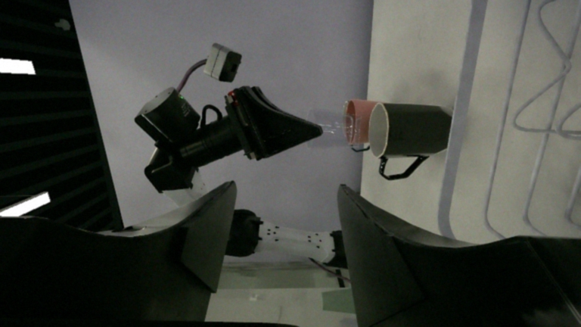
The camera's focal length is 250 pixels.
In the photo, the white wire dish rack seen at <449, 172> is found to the right of the gripper.
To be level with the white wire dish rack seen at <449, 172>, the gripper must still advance 4.4 cm.
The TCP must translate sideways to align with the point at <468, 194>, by 25.0 cm right.
